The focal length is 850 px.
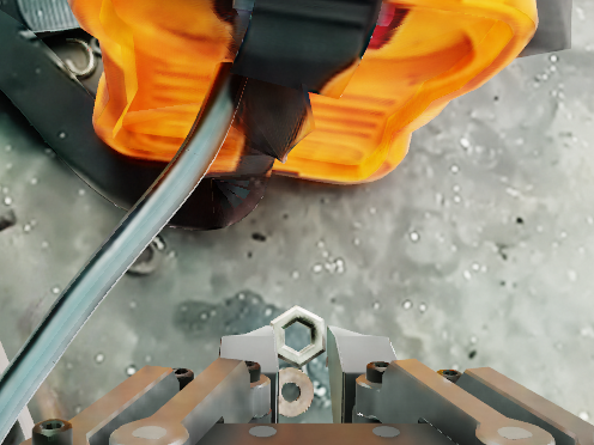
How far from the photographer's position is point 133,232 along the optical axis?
25.7 cm

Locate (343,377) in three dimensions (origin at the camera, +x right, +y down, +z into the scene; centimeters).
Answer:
(0.9, 3.1, 17.4)

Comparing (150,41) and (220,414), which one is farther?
(150,41)

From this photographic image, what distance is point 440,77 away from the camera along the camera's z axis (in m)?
0.317

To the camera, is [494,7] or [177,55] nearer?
[494,7]

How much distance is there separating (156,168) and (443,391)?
306 millimetres

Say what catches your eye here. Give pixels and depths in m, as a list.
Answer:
- small nut [315, 322]: 0.228 m
- small washer [296, 410]: 0.423 m

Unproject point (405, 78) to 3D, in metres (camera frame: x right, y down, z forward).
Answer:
(0.041, -0.055, 0.322)

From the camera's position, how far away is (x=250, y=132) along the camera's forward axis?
31.9 centimetres

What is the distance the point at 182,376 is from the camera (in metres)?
0.158

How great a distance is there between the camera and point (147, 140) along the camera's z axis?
415mm

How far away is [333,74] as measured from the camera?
0.271 m

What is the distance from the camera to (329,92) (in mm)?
278

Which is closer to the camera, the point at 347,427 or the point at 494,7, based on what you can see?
the point at 347,427

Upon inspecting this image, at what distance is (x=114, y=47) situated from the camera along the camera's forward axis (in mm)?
308

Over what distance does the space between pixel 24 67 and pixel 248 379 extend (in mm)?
316

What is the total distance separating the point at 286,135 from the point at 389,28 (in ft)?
0.166
